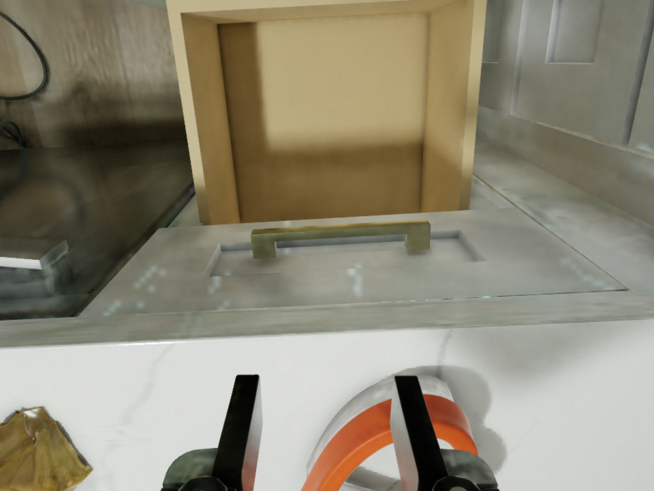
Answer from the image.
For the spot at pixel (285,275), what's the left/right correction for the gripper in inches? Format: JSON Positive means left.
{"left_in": 1.1}
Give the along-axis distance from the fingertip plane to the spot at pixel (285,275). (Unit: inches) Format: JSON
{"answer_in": 7.8}
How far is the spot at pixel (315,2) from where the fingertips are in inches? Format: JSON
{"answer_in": 16.1}
